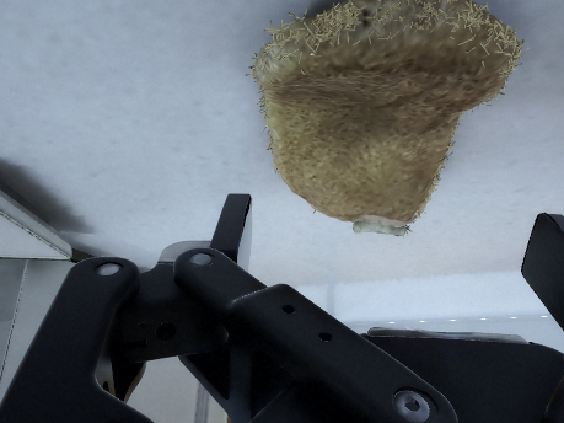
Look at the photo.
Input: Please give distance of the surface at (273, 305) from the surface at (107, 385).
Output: 32 mm
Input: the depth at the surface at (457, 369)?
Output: 89 mm
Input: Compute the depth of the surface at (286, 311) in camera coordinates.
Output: 92 mm
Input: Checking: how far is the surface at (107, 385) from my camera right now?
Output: 91 mm
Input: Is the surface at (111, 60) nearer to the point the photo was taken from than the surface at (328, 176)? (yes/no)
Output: yes
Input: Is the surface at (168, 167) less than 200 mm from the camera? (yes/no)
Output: no
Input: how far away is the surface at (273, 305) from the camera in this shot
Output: 91 mm
